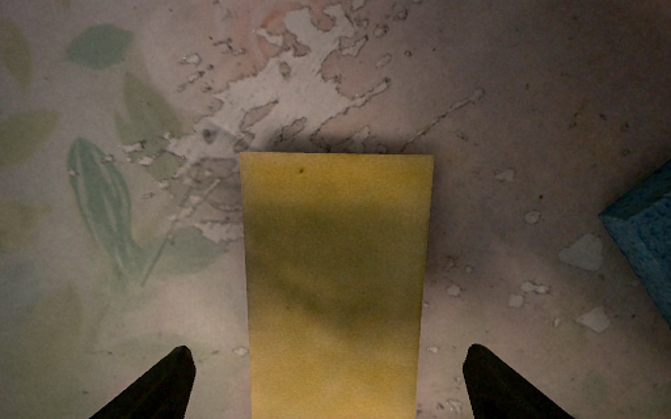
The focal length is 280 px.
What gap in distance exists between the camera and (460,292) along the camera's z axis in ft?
0.429

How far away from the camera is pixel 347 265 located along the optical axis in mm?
105

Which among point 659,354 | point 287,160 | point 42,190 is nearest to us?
point 287,160

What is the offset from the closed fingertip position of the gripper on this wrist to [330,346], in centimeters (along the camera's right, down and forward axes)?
(0.0, 0.4, 1.6)

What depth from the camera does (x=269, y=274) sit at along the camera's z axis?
0.344 ft

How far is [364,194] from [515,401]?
71mm

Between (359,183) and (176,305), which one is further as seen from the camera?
(176,305)

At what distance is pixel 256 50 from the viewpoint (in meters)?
0.111

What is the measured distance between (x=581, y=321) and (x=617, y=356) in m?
0.029

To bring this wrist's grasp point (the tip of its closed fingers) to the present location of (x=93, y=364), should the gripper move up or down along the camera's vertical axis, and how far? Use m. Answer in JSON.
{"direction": "down", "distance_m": 0.024}

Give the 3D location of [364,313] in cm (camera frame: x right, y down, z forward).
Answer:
(1.2, 4.1, 10.9)

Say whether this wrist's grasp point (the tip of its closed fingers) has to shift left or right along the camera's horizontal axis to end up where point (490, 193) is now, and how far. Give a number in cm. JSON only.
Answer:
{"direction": "right", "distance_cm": 7.0}

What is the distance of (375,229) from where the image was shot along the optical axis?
0.338 ft

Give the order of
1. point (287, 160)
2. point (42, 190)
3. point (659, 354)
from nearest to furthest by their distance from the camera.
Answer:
point (287, 160) < point (42, 190) < point (659, 354)

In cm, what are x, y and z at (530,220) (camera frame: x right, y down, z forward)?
(8.8, 0.5, 12.6)

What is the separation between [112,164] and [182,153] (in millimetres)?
30

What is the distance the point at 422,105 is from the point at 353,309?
0.088m

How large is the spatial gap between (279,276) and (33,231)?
0.371 ft

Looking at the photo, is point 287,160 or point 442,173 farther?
point 442,173

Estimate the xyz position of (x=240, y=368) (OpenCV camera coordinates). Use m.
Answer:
(-0.046, 0.077, 0.135)

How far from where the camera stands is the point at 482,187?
0.402 feet

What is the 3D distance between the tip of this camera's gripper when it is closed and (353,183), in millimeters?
60

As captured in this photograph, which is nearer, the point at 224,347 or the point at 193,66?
the point at 193,66

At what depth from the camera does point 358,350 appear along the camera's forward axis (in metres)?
0.111

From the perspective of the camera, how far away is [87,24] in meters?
0.108

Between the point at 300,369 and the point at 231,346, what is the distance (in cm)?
4.1

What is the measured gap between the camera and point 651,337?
0.137 m
